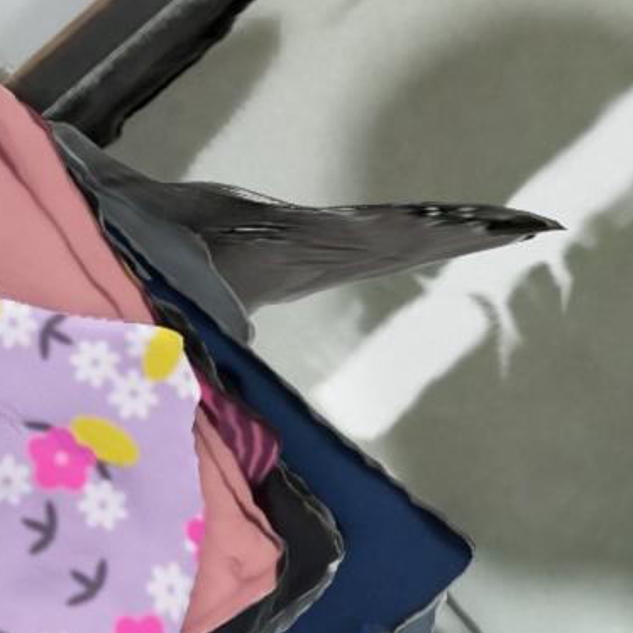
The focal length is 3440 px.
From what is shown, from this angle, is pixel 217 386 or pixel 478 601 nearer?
pixel 217 386

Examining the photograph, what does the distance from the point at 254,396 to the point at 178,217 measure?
0.07 m

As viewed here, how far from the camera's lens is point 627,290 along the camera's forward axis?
1.21m

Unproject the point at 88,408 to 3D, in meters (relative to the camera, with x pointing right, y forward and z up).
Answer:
(-0.061, 0.916, -0.025)

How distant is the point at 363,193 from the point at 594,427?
0.380 ft

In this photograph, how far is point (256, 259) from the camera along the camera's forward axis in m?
1.05

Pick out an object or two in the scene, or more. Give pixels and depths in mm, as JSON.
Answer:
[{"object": "folded black garment", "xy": [305, 530], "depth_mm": 930}]

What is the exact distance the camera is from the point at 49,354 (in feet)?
3.00

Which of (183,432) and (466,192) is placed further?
(466,192)

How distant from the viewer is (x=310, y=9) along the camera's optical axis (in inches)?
48.06

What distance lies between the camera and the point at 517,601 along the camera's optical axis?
118.0 centimetres

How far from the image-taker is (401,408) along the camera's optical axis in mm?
1194

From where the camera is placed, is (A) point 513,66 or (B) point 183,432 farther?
(A) point 513,66

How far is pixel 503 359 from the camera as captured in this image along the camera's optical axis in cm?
120.6

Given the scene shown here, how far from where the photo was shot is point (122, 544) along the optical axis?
35.61 inches

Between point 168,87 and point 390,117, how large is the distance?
0.08 metres

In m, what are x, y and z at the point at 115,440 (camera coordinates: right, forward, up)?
(-0.053, 0.916, -0.033)

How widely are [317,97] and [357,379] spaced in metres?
0.10
